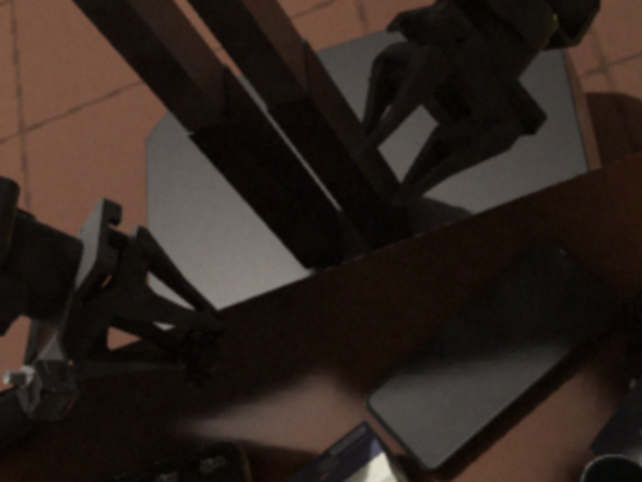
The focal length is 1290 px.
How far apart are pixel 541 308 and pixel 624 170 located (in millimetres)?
117

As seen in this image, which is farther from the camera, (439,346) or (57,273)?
(439,346)

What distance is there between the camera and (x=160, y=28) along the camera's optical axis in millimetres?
1258

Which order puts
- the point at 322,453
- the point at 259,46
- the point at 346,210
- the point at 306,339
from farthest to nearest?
the point at 346,210 → the point at 259,46 → the point at 306,339 → the point at 322,453

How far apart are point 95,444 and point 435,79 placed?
38.9cm

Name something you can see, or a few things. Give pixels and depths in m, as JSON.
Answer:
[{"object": "black open case", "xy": [231, 475], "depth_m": 0.888}, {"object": "black flat slab", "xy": [508, 315], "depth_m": 0.875}]

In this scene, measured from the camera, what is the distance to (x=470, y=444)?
848 millimetres

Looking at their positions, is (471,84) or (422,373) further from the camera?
(422,373)

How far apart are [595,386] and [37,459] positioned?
420 mm

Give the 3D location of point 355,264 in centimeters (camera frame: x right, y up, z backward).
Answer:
(2.5, -1.7, -94.7)

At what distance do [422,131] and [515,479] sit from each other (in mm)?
921

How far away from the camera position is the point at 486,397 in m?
0.855

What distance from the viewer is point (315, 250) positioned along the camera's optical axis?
163.3cm

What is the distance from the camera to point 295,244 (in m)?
1.616

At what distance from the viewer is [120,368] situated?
0.803 metres

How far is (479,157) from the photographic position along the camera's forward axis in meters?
0.801

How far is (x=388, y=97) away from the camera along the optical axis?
0.818 meters

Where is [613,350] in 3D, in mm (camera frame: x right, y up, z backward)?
(189, -71, -848)
